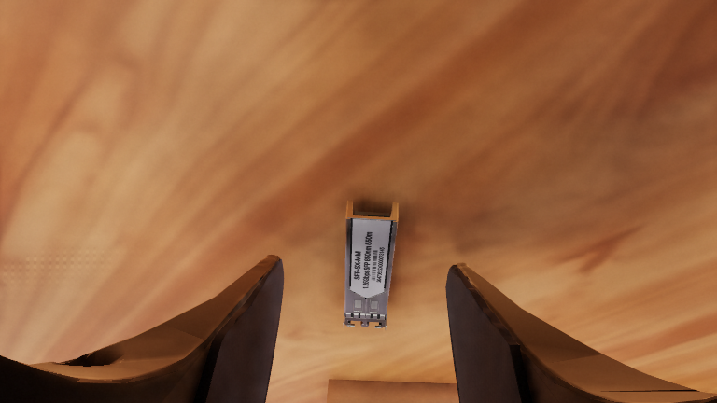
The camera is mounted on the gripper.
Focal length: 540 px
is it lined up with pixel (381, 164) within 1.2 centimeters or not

no

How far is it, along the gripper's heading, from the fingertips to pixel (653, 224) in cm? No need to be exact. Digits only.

1

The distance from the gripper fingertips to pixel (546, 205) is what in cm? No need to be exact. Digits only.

5

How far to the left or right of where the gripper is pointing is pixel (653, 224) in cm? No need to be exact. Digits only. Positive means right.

+8

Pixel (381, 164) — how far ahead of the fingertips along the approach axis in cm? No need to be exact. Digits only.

1

